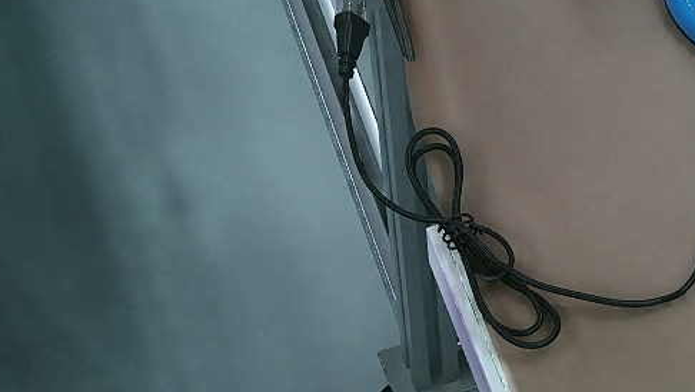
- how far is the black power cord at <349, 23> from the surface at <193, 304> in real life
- 0.83 metres
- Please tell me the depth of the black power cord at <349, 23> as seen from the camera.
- 1.63 metres
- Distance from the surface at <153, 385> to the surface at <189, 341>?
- 0.05 metres
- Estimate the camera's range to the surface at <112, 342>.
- 2.40 metres
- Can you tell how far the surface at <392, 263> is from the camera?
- 2.14 metres
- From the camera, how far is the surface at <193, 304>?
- 2.42 metres
